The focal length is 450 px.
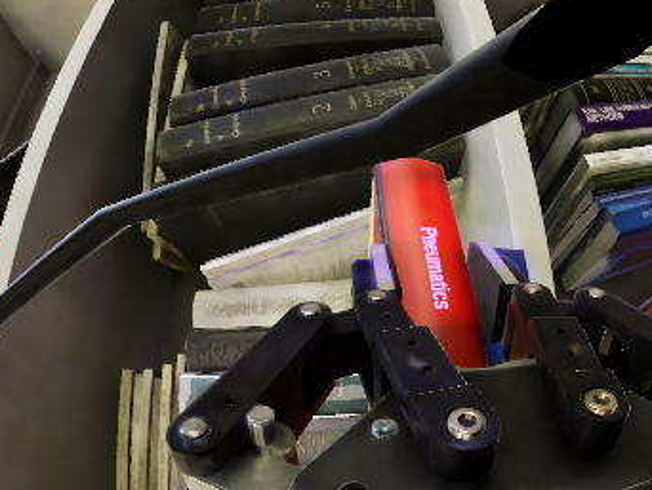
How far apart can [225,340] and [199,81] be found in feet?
0.96

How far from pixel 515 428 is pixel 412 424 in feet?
0.07

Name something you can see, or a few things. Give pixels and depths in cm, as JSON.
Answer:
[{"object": "large dark volume", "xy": [330, 75], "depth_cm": 40.8}]

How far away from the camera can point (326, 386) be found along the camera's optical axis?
11.9cm

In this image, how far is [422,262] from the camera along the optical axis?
0.15m

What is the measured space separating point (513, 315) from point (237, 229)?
328 mm

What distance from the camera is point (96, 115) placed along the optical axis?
39.4cm

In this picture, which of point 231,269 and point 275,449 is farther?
point 231,269

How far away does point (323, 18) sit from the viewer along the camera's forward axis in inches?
18.44

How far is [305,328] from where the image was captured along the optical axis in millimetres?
109

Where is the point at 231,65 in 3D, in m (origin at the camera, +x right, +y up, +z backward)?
(-0.107, 0.197, -0.464)

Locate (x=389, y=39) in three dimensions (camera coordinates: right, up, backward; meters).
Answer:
(0.066, 0.217, -0.436)

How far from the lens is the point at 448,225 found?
0.17 m

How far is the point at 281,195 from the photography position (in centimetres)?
38.0

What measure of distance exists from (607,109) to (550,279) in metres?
0.30

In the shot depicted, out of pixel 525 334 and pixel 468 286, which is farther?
pixel 468 286

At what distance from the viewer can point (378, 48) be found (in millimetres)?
448

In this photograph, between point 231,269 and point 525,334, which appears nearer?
point 525,334
